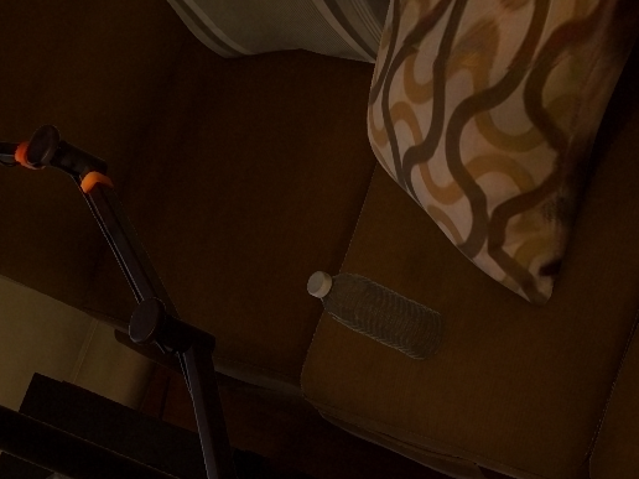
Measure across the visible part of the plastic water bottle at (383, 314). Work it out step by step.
Physical span ≈ 6.1 cm
Edges: (372, 339), (395, 292)
Span in the image = √((395 - 372)² + (339 - 292)²) = 52 px
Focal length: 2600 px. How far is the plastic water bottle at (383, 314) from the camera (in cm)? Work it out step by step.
Depth = focal length × physical span / span in the image = 2600 × 6.1 / 52 = 305.0 cm
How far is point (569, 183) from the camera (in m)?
2.943
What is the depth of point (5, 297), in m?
4.280
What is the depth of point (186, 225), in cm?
368.4
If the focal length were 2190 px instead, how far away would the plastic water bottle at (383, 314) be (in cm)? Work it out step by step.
Depth = focal length × physical span / span in the image = 2190 × 6.1 / 52 = 256.9 cm
